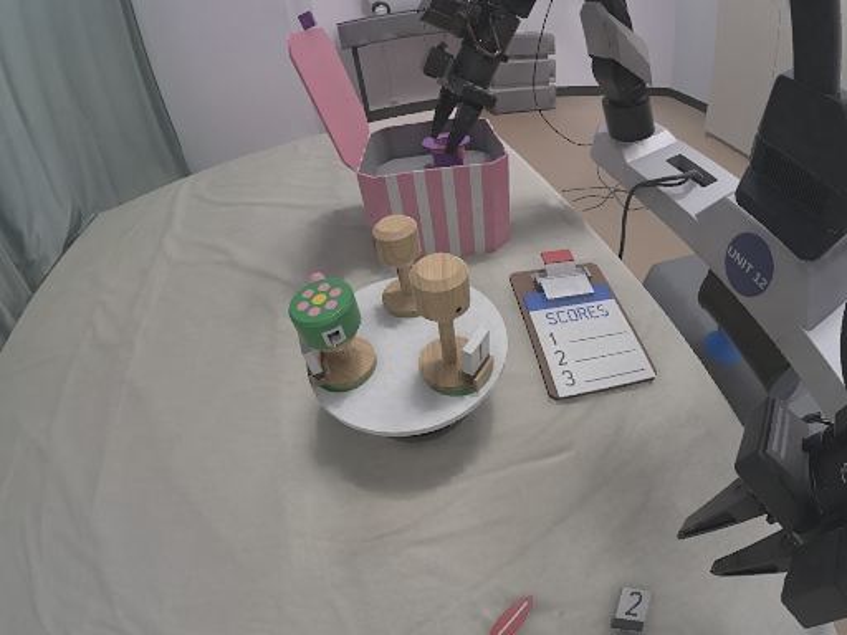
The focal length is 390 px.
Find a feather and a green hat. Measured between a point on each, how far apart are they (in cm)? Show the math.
Feather: pixel (515, 619), depth ≈ 22.5 cm
Green hat: pixel (326, 298), depth ≈ 27.5 cm
Gap in the image plane ≈ 27.8 cm
Depth gap = 27.5 − 22.5 = 5.0 cm
Total distance = √(gap in the image plane² + depth gap²) = √(27.8² + 5.0²) = 28.2 cm
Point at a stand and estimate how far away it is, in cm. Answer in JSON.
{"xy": [445, 364], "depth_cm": 30.6}
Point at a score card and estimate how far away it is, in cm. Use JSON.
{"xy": [576, 346], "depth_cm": 39.6}
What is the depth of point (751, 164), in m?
0.303
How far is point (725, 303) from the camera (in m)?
0.421
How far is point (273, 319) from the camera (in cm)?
50.7
